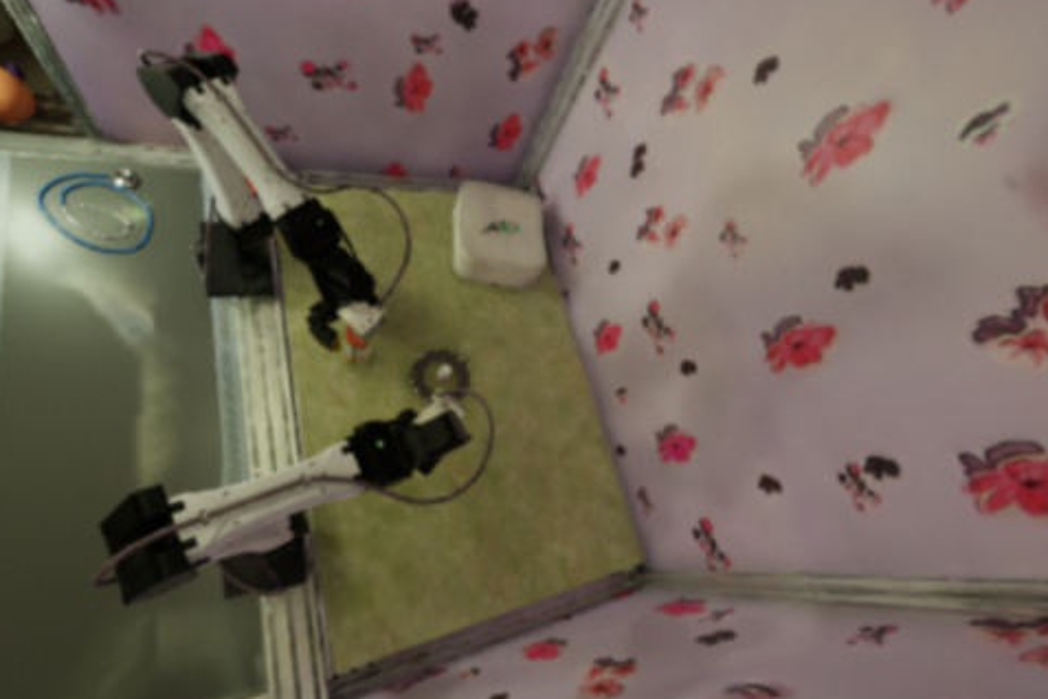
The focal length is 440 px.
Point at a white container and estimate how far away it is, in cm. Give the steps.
Position in the image: (517, 249)
Endpoints: (499, 186), (499, 285)
Size in pixels = 285 − 186 = 99 px
True size ≈ 27.8 cm
Distance = focal length × true size / size in pixels = 440 × 27.8 / 99 = 123.6 cm
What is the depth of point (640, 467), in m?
1.078
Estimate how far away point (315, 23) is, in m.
0.865
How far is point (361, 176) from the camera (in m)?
1.221
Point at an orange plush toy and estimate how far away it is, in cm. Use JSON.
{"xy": [3, 102], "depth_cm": 85.1}
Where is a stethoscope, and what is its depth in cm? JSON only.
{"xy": [119, 176], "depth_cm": 92.5}
